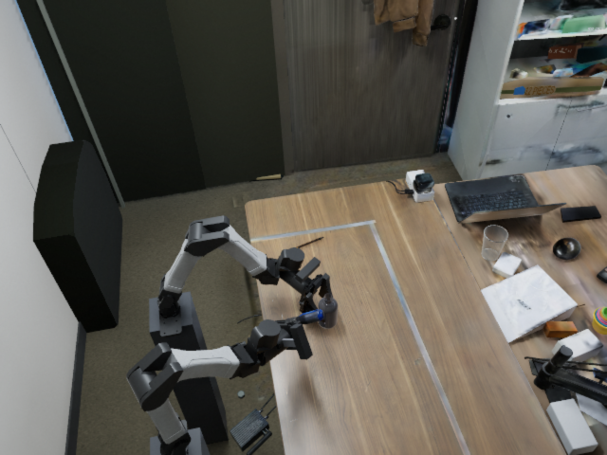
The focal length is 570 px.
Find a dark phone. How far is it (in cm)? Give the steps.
Position in the image: (587, 215)
Edge pixels: (561, 215), (599, 211)
Size in pixels = √((599 - 561)² + (215 - 211)²) = 38 px
Physical size ≈ 15.0 cm
Depth = focal length × physical size / size in pixels = 570 × 15.0 / 38 = 225.0 cm
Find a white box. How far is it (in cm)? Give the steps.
Position in the image: (571, 437)
Edge pixels: (557, 434), (585, 420)
Size in pixels = √((585 - 557)² + (434 - 420)²) = 31 px
Physical size ≈ 8.4 cm
Depth = focal length × physical size / size in pixels = 570 × 8.4 / 31 = 154.5 cm
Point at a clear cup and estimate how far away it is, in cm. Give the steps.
Position in the image: (490, 235)
Edge pixels: (492, 260), (496, 225)
Size in pixels = √((496 - 492)² + (260 - 225)²) = 35 px
Physical size ≈ 12.8 cm
Depth = focal length × physical size / size in pixels = 570 × 12.8 / 35 = 208.5 cm
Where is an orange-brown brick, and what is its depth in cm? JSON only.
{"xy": [561, 332], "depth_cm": 180.7}
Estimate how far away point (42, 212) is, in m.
2.472
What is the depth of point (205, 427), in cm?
235.9
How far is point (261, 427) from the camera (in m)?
2.128
